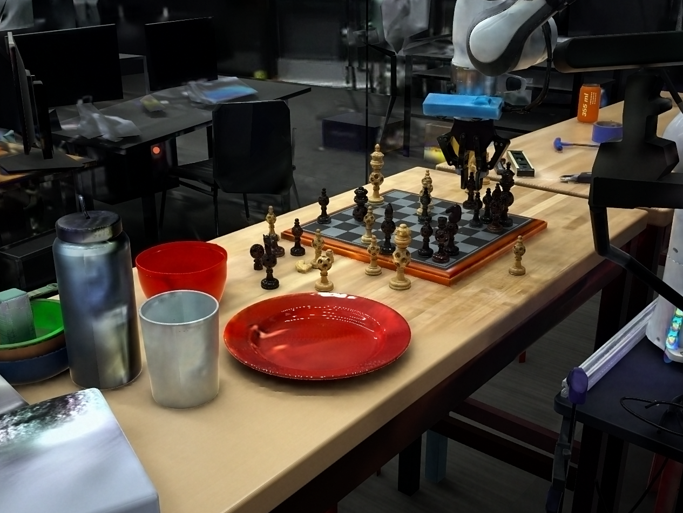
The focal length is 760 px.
Of the dark water bottle at (102,274) and the red plate at (283,347), the shallower in depth is the dark water bottle.
The extra depth of point (618,299) over the light grey cup at (176,331) is 80.6 cm.
As the crow flies, point (618,299) to the light grey cup at (176,331) is 113.3 cm.
Measured from the camera, point (427,462) is 232.2 cm away.
In terms of distance to the camera, between point (302,478) and point (495,348) the larger belongs to point (495,348).
The distance of the dark water bottle at (102,274) from the red plate at (283,347) is about 27.2 cm.
Point (232,471) is at a depth of 80.1 cm.
